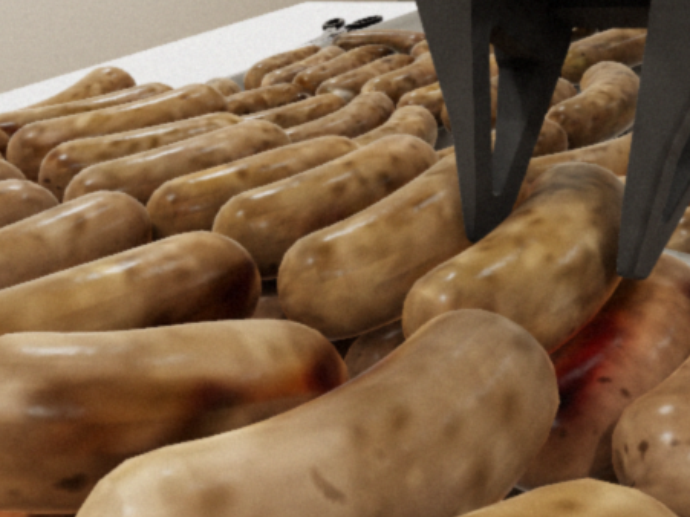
The estimated depth of the spot at pixel column 582, row 386 from the camera is 18.0 cm.
Between the spot at pixel column 23, row 438 and the spot at pixel column 103, row 169, the more distant from the lens is the spot at pixel column 103, row 169.
Going straight from the spot at pixel column 605, row 479 to the spot at pixel column 416, row 468 covers 7.9 cm.
Measured from the camera, the spot at pixel column 208, row 479 is 10.6 cm away.
The straight-line distance between the spot at pixel column 582, row 386 and the spot at pixel column 208, row 479 is 10.5 cm.
Ranking the spot at pixel column 416, row 468 and the spot at pixel column 450, row 14 by depth, the farther comes out as the spot at pixel column 450, row 14.
The depth of the spot at pixel column 605, row 479 is 18.1 cm.
Taking depth into account, the spot at pixel column 450, row 14 and the spot at pixel column 103, row 169 are 14.4 cm apart.
